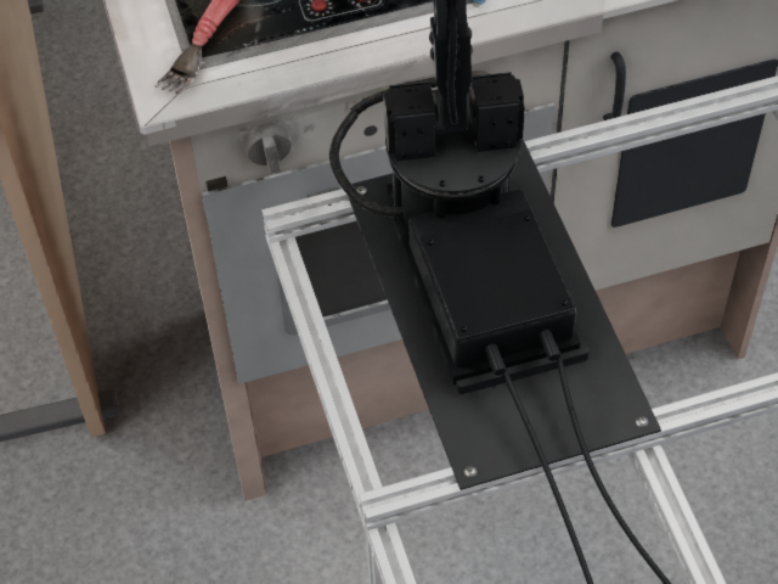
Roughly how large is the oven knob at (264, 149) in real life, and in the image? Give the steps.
Real span ≈ 4.0 cm
Opposite edges: (257, 164), (277, 124)
Span in the image = √((277 - 257)² + (164 - 124)²) = 45 px
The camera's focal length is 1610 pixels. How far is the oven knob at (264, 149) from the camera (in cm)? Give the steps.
Distance = focal length · real span / span in the image = 1610 · 4.0 / 45 = 143.1 cm
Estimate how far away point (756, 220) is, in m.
1.721
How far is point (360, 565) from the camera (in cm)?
181.8
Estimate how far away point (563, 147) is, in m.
1.287
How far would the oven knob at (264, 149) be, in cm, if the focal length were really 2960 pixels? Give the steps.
Distance = focal length · real span / span in the image = 2960 · 4.0 / 45 = 263.1 cm
